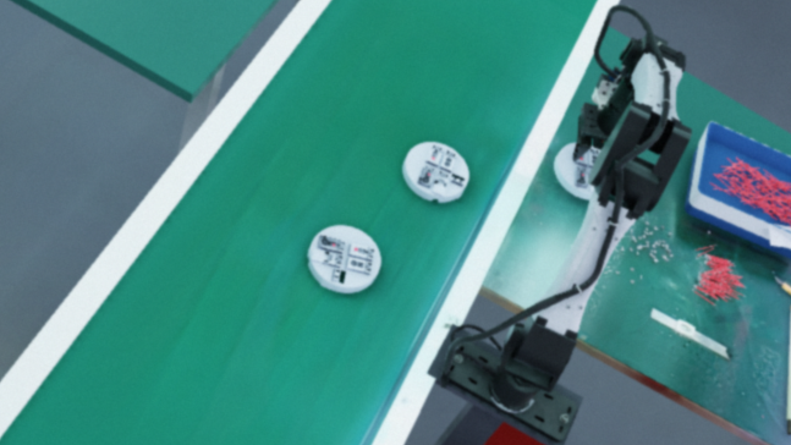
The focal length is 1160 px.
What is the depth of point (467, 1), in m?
2.08
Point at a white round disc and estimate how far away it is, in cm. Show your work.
Pixel: (426, 169)
Edge pixels: (405, 157), (465, 187)
Size in pixels = √((465 - 405)² + (187 - 157)²) = 67 px
Physical size ≈ 10.5 cm
Distance = focal length · physical size / size in pixels = 1160 · 10.5 / 67 = 181.8 cm
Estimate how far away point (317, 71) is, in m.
1.87
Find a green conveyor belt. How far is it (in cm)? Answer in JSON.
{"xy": [164, 380], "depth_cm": 150.3}
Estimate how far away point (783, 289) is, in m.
1.98
